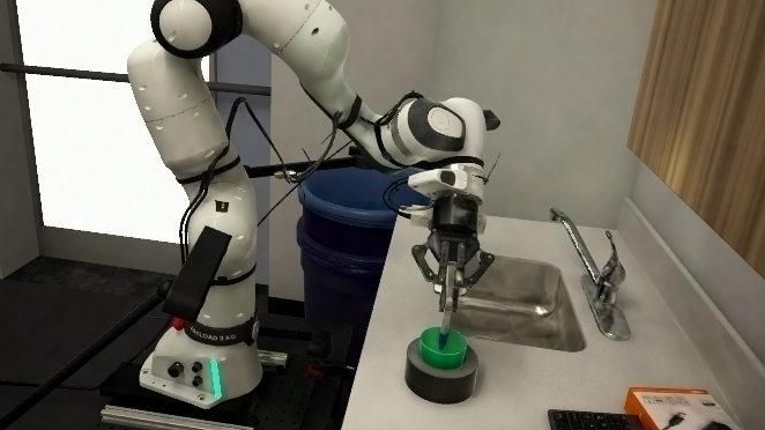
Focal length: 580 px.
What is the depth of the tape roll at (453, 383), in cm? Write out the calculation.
Real size ≈ 11.4 cm
Edge pixels: (405, 366), (475, 378)
Size in the image = sqrt((475 - 405)^2 + (378 - 366)^2) = 71 px
Depth = focal length * real size / size in the image = 580 * 11.4 / 71 = 93.1 cm
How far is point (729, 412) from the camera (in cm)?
94.8
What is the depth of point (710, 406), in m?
0.894
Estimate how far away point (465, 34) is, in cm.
202.4
